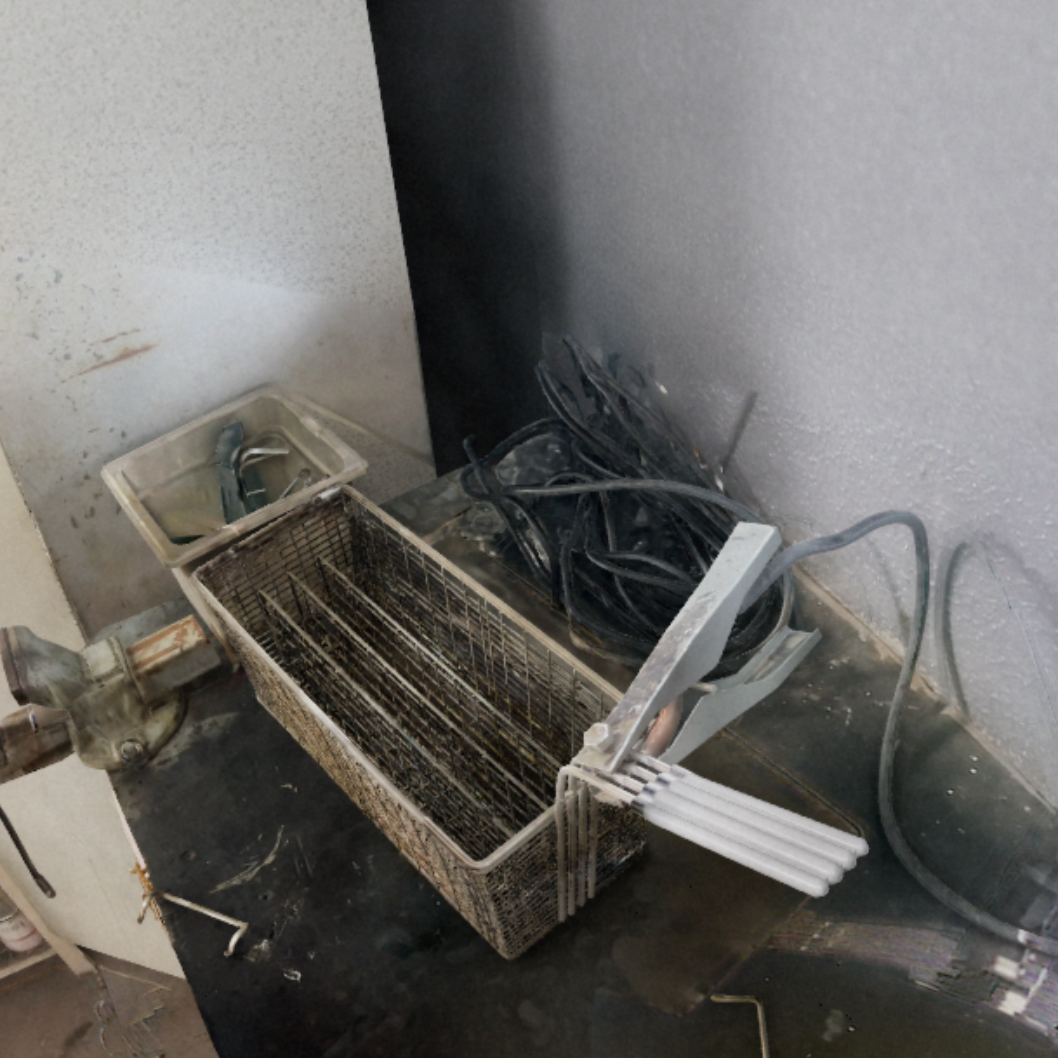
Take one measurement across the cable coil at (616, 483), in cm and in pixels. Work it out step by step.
Real size ≈ 19.3 cm
Opposite edges: (533, 573), (670, 427)
Apparent size = √((670 - 533)² + (573 - 427)²) = 200 px
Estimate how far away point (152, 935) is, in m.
1.710
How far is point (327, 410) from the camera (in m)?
1.057
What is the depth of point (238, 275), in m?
0.928
